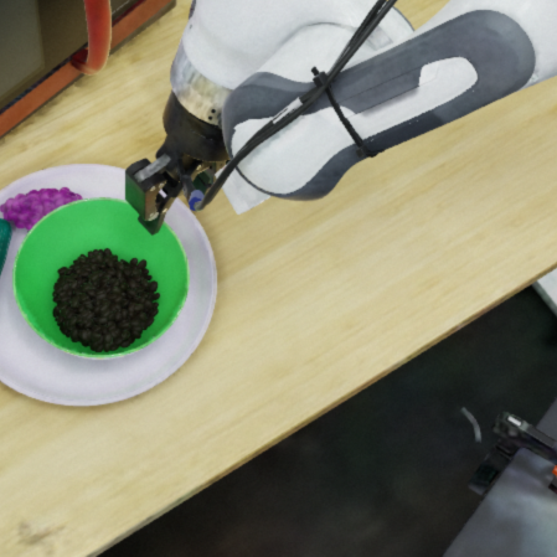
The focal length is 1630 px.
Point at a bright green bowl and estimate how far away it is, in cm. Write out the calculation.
Pixel: (34, 287)
Edges: (23, 238), (175, 319)
Size in pixels = sqrt((175 - 23)^2 + (319 - 238)^2) = 172 px
True size: about 15.6 cm
Distance = focal length * true size / size in pixels = 1630 * 15.6 / 172 = 147.8 cm
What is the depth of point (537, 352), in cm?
241.0
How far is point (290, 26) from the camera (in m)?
1.215
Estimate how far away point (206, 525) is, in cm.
226.4
